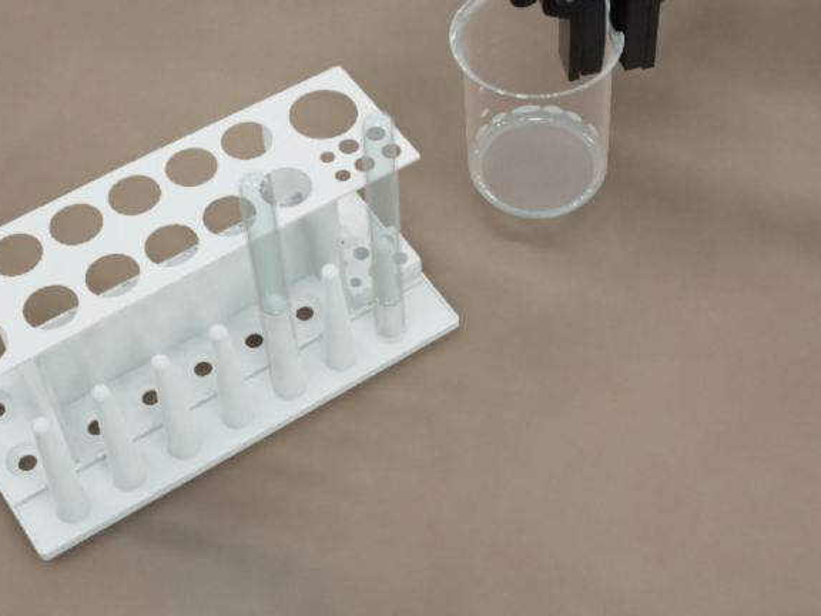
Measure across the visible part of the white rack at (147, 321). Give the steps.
Physical span ~ 13.9 cm
Edges: (114, 171), (265, 436)
Span in pixels = sqrt((265 - 114)**2 + (436 - 171)**2) = 305 px
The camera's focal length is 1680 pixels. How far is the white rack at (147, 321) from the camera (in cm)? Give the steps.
Depth = focal length * physical span / span in pixels = 1680 * 13.9 / 305 = 76.6 cm
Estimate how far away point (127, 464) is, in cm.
74.0
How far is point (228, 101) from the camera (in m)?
0.900
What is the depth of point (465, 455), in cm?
77.1
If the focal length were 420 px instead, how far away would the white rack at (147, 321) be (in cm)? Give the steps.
Depth = focal length * physical span / span in pixels = 420 * 13.9 / 305 = 19.1 cm
